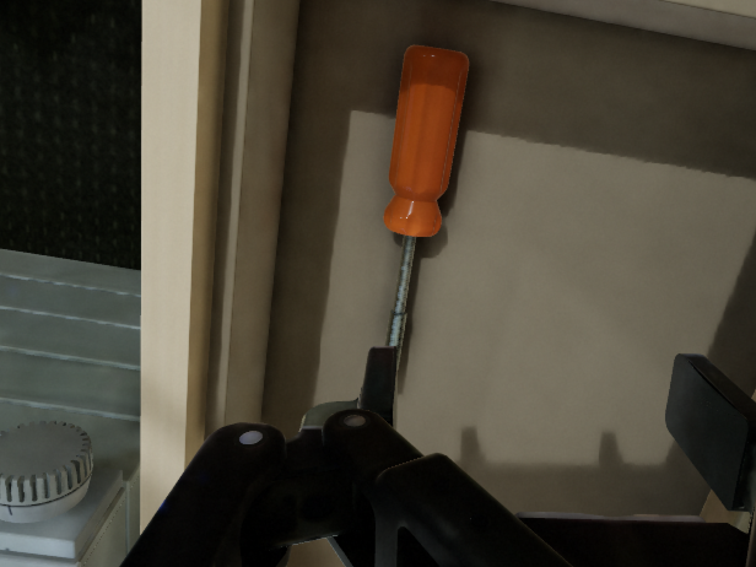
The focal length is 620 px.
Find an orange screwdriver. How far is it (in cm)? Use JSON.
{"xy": [427, 66], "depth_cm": 27.5}
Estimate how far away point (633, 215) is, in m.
0.33
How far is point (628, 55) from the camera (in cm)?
30.1
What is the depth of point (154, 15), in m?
0.19
